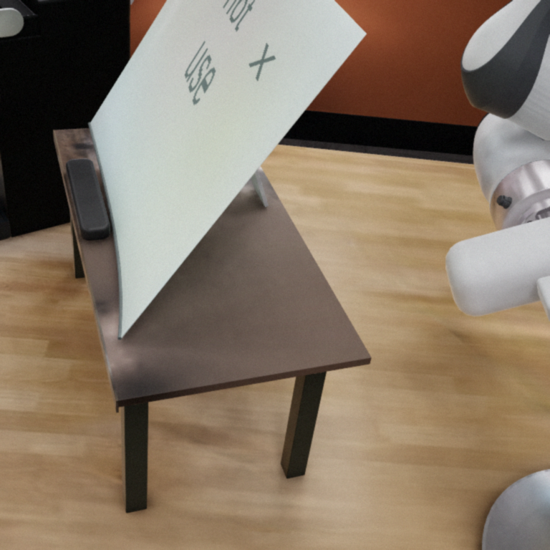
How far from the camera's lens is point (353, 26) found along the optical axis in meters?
0.572

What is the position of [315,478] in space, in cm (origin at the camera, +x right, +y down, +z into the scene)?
(4.1, 20.7, 80.3)

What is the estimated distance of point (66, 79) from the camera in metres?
0.964

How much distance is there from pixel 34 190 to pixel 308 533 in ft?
1.862

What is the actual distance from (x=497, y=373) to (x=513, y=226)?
29.4 cm

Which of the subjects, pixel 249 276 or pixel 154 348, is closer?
pixel 154 348

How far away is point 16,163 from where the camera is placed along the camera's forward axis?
0.991 metres

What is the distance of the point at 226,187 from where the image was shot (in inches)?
24.27

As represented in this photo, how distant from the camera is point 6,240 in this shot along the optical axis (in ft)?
3.445

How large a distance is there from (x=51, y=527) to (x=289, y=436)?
9.33 inches

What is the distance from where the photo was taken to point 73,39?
939 mm

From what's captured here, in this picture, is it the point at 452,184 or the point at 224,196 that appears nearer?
the point at 224,196

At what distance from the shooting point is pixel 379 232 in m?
1.160

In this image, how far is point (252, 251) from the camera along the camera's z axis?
76.5 cm

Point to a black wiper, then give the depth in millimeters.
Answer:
(95, 212), 762 millimeters

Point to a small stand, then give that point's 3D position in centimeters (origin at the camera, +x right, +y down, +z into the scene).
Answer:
(171,252), at (-8.4, -1.8, 64.2)

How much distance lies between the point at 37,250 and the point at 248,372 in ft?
1.671

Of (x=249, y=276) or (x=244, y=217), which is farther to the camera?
(x=244, y=217)

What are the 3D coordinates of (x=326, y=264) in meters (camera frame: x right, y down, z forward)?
(0.070, -0.014, 1.085)
